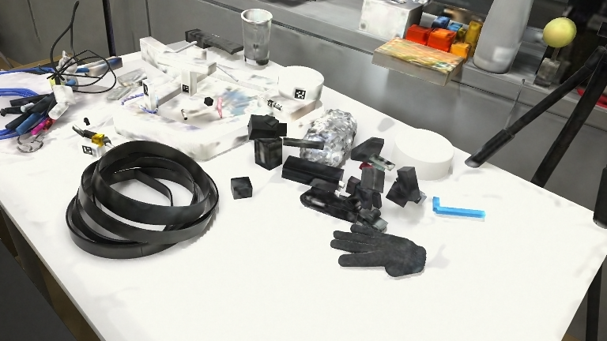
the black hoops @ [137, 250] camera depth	68.3 cm
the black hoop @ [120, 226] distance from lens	66.3 cm
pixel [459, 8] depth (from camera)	162.3 cm
